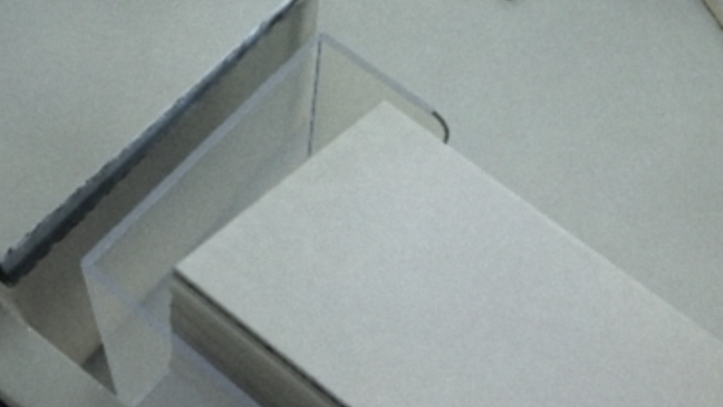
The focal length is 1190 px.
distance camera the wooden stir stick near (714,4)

23.4 in

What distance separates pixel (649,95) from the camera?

22.4 in

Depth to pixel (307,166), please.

12.9 in

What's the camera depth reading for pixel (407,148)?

13.2 in

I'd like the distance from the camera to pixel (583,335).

12.4 in

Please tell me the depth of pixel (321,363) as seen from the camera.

11.8 in

